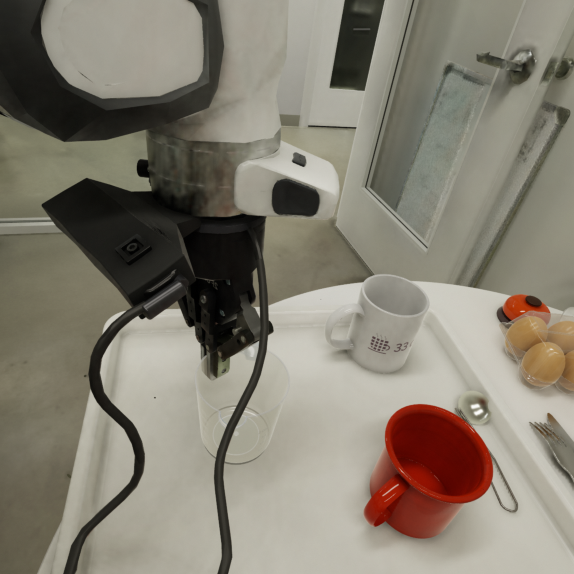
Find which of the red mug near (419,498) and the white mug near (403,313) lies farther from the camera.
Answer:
white mug
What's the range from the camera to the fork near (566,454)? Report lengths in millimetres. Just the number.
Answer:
452
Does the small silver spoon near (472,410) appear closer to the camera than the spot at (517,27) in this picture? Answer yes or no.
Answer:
yes
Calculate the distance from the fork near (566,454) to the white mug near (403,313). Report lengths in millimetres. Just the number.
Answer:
229
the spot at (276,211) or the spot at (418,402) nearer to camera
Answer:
spot at (276,211)
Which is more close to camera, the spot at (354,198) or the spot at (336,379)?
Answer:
spot at (336,379)
